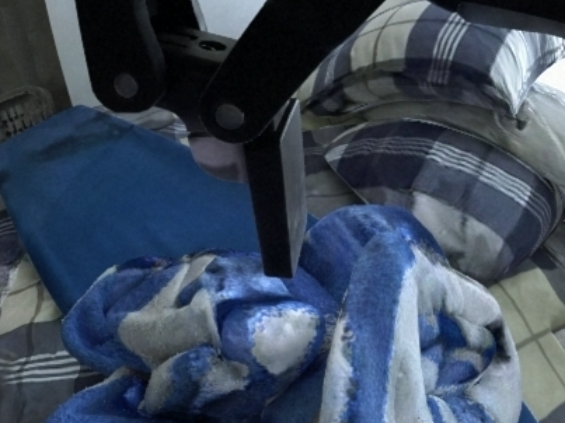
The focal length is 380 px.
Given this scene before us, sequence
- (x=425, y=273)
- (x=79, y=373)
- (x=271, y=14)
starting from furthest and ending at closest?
(x=79, y=373)
(x=425, y=273)
(x=271, y=14)

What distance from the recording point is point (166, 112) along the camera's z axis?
1002mm

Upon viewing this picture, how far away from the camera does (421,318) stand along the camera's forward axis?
242 millimetres

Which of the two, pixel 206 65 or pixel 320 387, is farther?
pixel 320 387

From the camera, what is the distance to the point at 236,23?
120.3 centimetres

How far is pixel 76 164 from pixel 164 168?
0.729 feet

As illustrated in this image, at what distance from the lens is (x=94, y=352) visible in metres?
0.269

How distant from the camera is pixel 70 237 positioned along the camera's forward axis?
0.512m

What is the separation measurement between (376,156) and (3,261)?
62.1 centimetres

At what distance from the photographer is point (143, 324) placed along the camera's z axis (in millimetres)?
239

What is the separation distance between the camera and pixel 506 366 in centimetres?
26.8

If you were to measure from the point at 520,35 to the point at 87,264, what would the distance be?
0.712 metres

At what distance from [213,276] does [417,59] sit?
0.470 metres

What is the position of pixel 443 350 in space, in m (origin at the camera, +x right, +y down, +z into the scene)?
(0.117, 0.097, 0.245)

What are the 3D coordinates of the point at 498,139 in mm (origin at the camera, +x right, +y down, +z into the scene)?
(325, -117, 513)

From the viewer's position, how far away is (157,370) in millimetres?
198

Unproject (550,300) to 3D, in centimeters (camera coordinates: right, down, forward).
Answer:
(34.5, 10.3, 40.0)

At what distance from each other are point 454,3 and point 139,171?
0.664 meters

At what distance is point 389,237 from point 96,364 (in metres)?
0.247

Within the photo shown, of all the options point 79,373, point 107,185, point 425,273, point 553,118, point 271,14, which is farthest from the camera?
point 107,185

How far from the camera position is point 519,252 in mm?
418

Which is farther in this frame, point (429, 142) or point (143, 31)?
point (429, 142)
